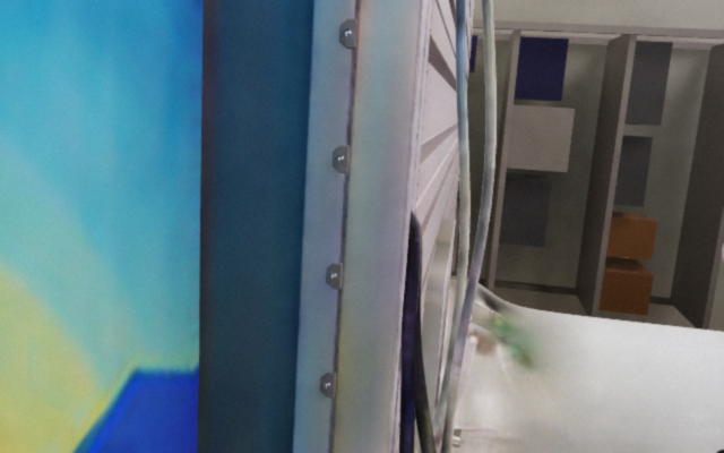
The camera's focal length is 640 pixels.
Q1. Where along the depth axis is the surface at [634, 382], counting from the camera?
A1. The depth is 42.7 cm.

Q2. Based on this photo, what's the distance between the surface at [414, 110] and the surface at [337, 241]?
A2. 5.0 cm

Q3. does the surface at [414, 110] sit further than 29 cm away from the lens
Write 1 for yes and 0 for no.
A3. 0

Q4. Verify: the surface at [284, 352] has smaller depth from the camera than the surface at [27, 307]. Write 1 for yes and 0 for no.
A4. 0

